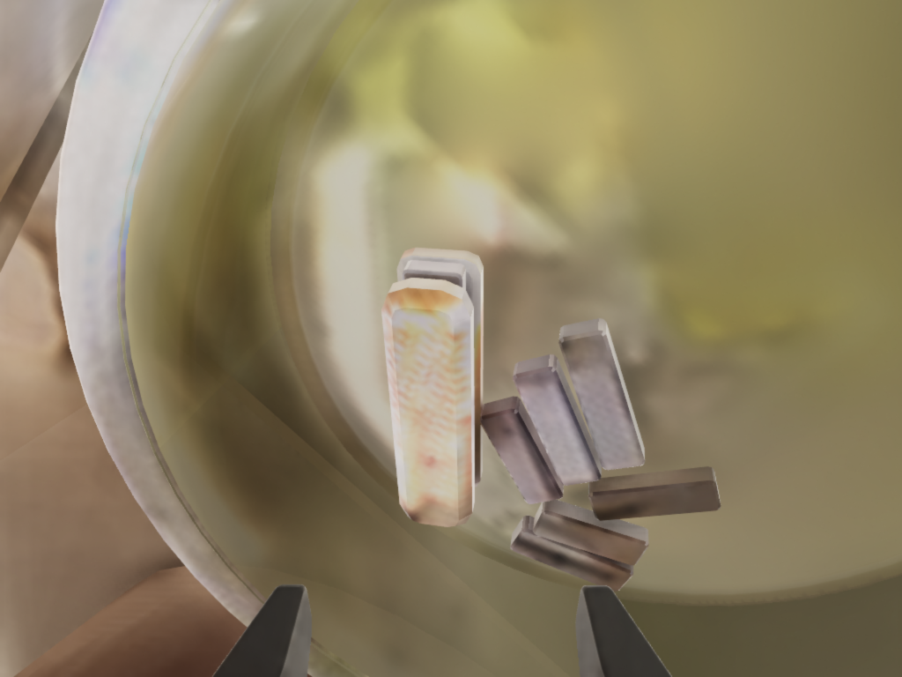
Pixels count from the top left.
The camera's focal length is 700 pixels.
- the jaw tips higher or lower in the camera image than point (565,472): Lower
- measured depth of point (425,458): 0.140 metres
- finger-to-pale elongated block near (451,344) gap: 0.042 metres
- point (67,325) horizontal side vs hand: Left
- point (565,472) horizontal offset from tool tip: Right: 0.026 metres
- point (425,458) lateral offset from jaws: Left: 0.004 metres
